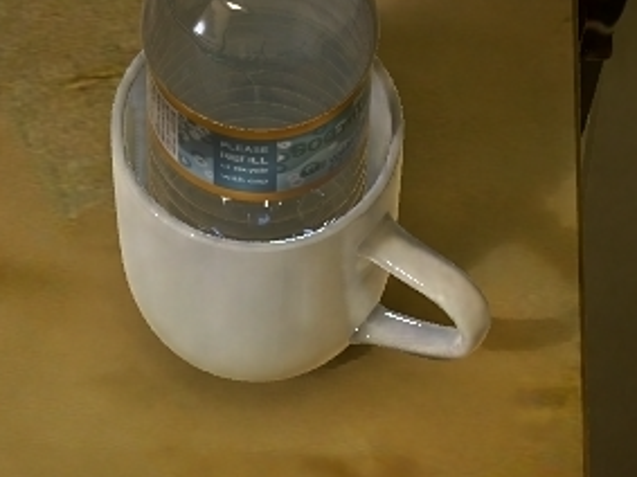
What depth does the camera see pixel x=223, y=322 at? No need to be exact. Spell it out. One hundred fourteen centimetres
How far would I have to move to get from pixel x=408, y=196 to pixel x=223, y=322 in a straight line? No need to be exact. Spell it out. Eleven centimetres
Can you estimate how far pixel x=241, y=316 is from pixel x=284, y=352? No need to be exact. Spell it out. Three centimetres
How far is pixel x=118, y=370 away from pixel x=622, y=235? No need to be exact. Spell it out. Sixty-eight centimetres
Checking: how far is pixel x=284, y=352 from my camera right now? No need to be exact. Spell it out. One hundred sixteen centimetres
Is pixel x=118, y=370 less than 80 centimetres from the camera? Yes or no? No
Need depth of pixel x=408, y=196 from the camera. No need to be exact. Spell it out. One hundred twenty-three centimetres
